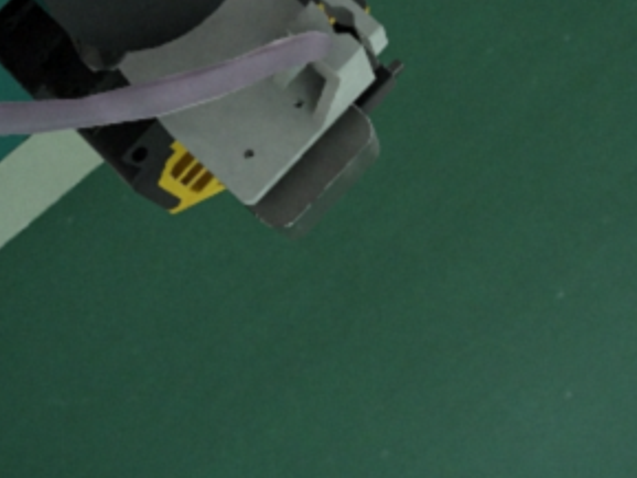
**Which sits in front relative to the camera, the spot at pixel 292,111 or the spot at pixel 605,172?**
the spot at pixel 292,111

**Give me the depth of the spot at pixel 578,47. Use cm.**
82.4 cm

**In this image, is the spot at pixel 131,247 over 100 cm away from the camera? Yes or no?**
no

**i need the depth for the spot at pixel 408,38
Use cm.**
82.1 cm

